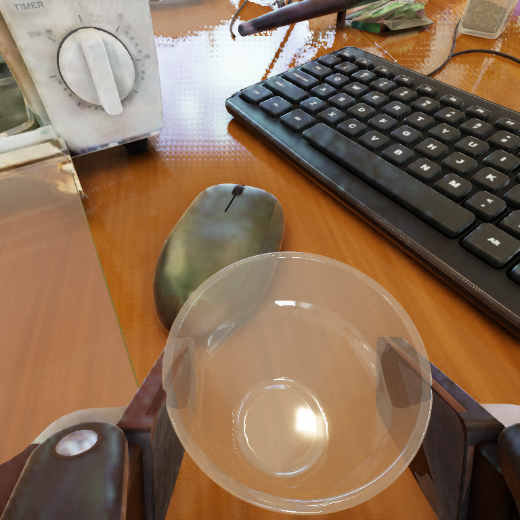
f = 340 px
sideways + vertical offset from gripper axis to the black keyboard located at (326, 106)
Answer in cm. 4.1cm to the right and 11.6cm up
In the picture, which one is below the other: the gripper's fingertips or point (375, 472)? Point (375, 472)
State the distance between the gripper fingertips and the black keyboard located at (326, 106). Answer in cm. 21.1cm
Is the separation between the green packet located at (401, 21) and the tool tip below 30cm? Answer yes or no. No
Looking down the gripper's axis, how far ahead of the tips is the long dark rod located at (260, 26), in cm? 24.8cm
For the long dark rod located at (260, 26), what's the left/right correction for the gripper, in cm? 0.7cm to the left
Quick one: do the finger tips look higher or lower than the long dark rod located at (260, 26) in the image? Lower
